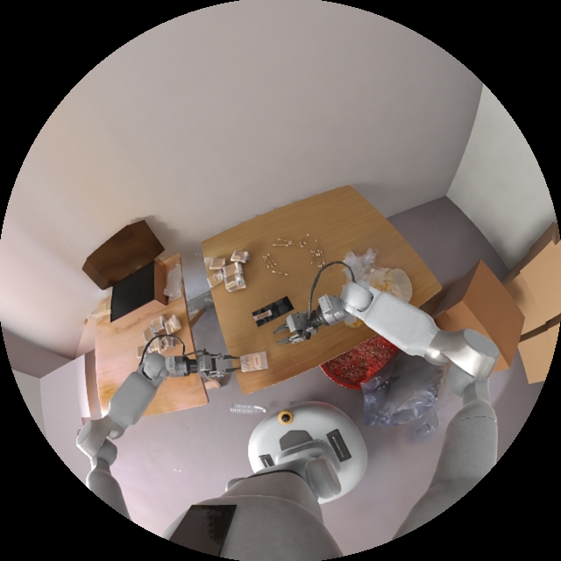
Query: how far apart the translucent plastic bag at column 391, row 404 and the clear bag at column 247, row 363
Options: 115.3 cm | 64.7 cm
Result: 64.7 cm
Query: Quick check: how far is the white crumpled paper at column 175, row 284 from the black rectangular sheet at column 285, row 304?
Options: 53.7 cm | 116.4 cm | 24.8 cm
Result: 53.7 cm
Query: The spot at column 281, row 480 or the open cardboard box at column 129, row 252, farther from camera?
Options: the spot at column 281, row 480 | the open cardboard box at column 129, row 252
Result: the open cardboard box at column 129, row 252
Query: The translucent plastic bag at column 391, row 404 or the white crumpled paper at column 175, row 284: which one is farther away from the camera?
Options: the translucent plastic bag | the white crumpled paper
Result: the white crumpled paper
